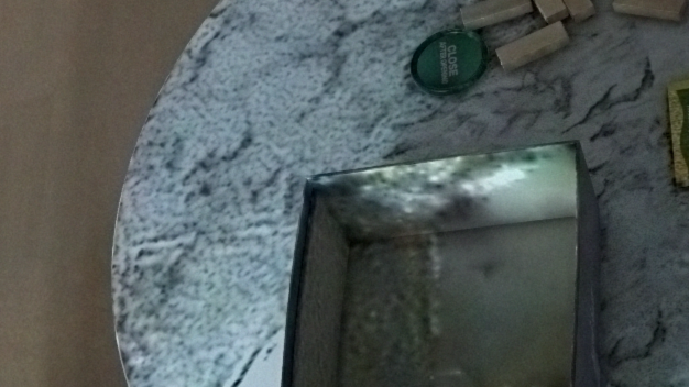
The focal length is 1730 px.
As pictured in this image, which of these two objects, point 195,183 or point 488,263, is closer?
point 488,263

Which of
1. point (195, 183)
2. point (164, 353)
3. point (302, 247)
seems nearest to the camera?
point (302, 247)

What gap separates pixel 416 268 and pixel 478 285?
70 millimetres

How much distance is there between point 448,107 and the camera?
5.991 feet

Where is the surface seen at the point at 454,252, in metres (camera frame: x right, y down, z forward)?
(0.109, 0.058, 1.714)

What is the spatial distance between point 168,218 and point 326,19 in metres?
0.294

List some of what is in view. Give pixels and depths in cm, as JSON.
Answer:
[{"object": "dark blue open box", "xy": [472, 314], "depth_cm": 166.5}, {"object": "green round lid", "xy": [433, 74], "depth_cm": 185.3}, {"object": "wooden block", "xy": [518, 53], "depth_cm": 181.6}]

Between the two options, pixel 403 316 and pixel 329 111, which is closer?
pixel 403 316

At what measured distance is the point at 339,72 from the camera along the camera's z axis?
190.6 cm

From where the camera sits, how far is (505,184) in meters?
1.658

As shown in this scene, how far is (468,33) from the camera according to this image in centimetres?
186.7

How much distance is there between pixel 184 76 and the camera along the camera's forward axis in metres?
1.982

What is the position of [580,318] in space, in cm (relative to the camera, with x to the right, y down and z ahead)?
(20.7, 10.9, 150.5)

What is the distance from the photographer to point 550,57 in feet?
5.963

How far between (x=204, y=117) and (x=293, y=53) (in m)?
0.123

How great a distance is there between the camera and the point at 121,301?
5.988 feet

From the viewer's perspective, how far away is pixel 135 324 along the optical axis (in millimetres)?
1801

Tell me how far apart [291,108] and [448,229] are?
0.884ft
